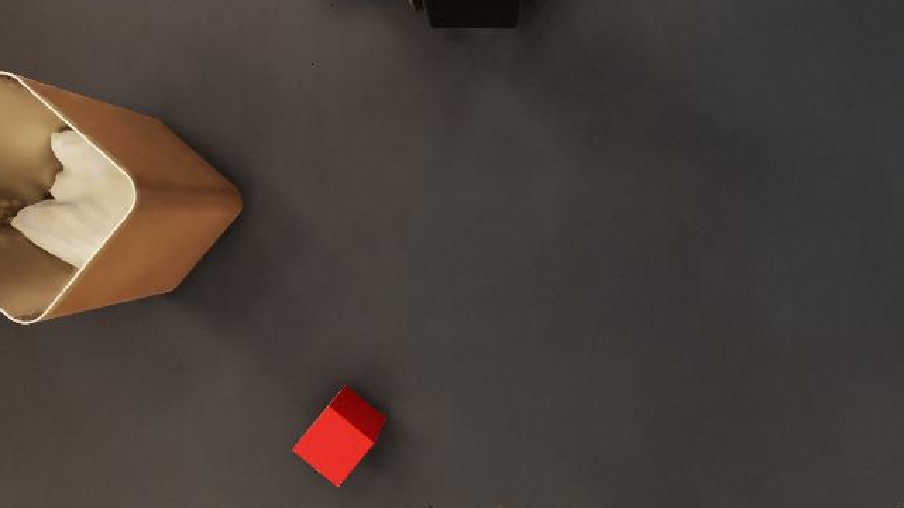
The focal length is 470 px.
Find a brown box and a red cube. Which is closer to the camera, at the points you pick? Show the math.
Brown box: at (182, 195), depth ≈ 20.6 cm
Red cube: at (343, 445), depth ≈ 23.3 cm
Depths: 20.6 < 23.3
Closer to the camera: brown box
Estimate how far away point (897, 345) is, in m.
0.26
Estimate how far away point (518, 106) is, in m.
0.25
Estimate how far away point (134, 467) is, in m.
0.27
